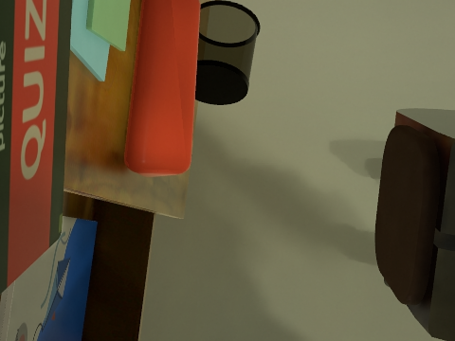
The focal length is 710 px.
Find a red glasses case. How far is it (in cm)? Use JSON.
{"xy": [168, 52], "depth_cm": 59.6}
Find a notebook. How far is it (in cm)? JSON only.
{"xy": [4, 302], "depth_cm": 68.1}
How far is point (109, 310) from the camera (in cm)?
97.0
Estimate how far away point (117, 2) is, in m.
0.487
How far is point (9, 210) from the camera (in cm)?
32.0
